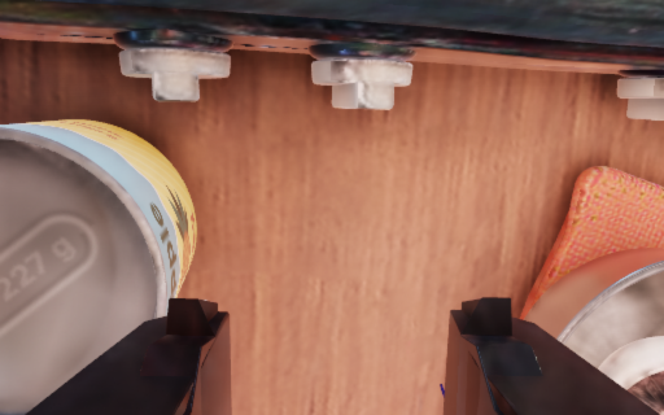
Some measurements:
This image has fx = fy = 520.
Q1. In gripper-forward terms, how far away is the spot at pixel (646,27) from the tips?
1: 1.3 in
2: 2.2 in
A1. 2

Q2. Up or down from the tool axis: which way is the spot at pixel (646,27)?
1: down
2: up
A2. 2

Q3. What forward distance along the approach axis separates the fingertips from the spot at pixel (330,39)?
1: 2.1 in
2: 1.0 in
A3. 1

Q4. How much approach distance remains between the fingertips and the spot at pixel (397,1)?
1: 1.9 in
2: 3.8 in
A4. 1

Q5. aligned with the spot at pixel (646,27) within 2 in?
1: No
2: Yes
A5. 1

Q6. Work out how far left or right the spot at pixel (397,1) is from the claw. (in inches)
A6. 0.5 in right

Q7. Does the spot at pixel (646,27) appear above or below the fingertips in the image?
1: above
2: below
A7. 1

